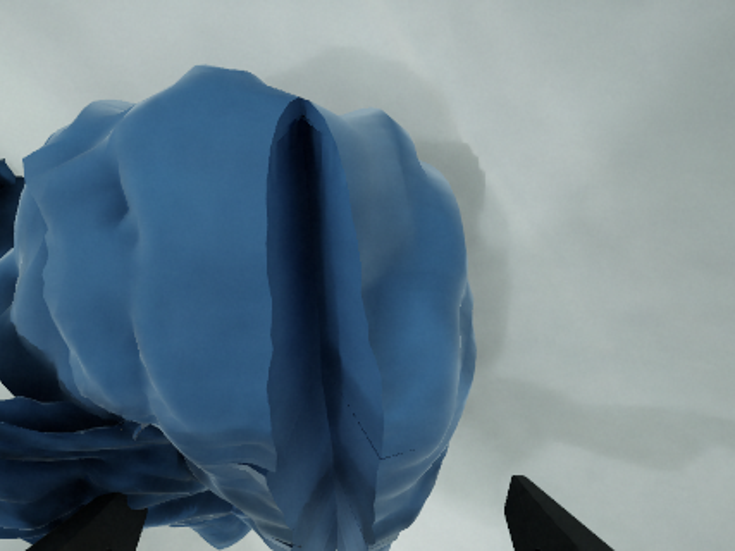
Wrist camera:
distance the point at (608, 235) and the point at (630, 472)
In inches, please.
4.2 in
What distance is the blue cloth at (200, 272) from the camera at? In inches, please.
1.6 in
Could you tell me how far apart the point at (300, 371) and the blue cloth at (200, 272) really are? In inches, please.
1.2 in
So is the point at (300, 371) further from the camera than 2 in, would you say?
Yes
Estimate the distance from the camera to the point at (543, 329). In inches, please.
4.5 in
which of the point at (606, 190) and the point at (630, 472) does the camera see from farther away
The point at (630, 472)
